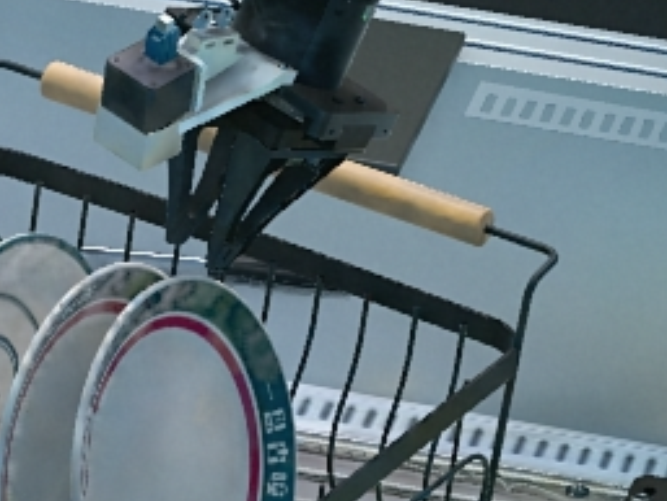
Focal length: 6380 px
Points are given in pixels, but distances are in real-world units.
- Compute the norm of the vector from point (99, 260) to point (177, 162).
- 41 centimetres
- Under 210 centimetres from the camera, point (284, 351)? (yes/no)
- no
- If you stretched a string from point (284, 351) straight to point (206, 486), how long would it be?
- 28 centimetres
